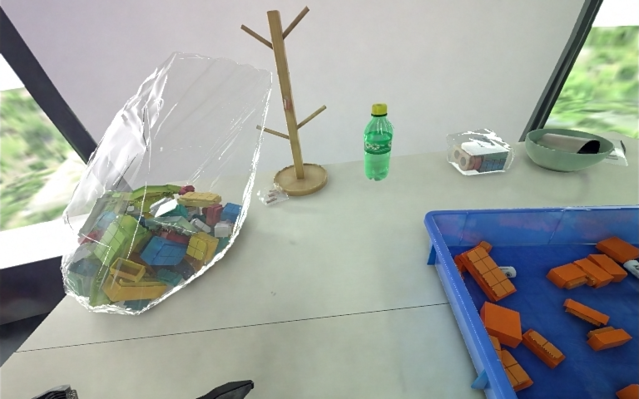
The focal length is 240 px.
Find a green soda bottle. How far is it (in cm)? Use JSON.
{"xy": [373, 150], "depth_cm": 51.0}
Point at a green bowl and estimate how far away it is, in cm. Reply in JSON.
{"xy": [537, 151], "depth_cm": 51.6}
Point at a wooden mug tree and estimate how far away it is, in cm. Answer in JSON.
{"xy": [294, 176], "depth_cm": 58.9}
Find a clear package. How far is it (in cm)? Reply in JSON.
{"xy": [487, 152], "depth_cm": 51.2}
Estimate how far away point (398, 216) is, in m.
0.455
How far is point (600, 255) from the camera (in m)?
0.323
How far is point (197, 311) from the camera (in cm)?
33.7
